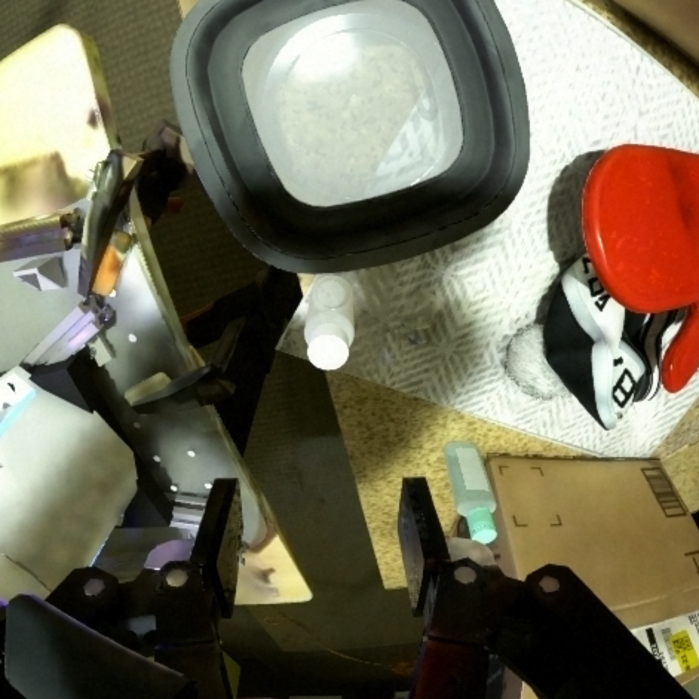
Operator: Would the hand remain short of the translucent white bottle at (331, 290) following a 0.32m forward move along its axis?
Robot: No
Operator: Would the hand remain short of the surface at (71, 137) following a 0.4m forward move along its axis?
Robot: No
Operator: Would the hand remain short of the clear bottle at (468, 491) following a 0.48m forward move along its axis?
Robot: No
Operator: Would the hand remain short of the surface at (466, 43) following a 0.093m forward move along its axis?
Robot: Yes
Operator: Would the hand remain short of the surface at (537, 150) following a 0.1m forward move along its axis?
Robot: Yes
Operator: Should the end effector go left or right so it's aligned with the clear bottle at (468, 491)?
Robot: Right
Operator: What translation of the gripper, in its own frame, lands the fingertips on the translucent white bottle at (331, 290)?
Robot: Right 0.009m, up 0.024m and forward 0.208m
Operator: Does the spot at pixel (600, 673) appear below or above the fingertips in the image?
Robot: Below
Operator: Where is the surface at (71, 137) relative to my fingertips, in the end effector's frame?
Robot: Left 0.179m, up 0.147m and forward 0.189m
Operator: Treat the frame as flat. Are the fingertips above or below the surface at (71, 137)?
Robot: Below
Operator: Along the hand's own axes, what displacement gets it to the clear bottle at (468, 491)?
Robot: Right 0.135m, down 0.156m and forward 0.204m
